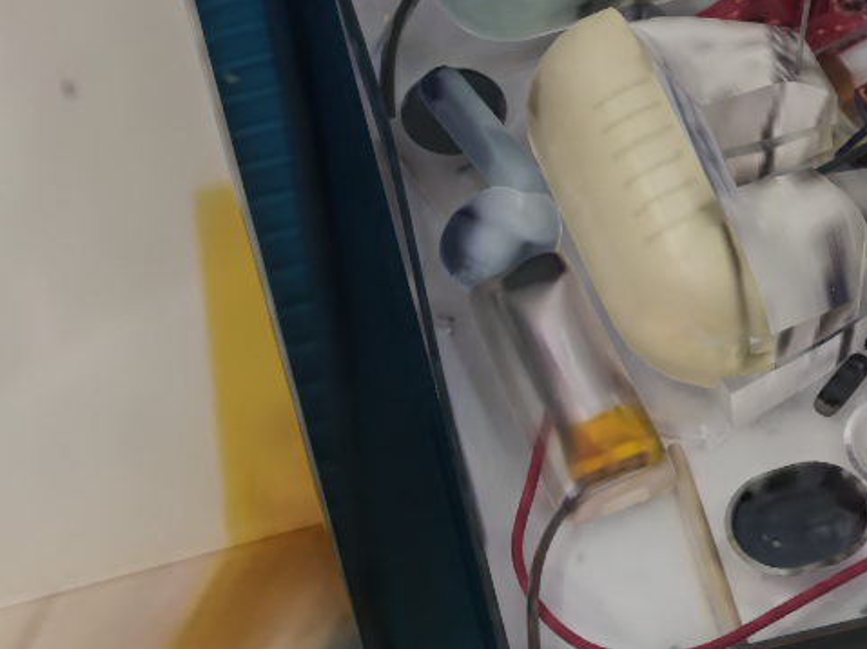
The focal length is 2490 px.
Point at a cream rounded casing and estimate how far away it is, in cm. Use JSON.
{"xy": [661, 216], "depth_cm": 30.7}
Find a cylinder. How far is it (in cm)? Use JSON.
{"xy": [537, 368], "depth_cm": 31.1}
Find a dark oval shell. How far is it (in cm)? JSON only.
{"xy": [826, 510], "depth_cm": 30.3}
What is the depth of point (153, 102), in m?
0.265
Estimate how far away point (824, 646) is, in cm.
28.7
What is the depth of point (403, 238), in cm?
33.5
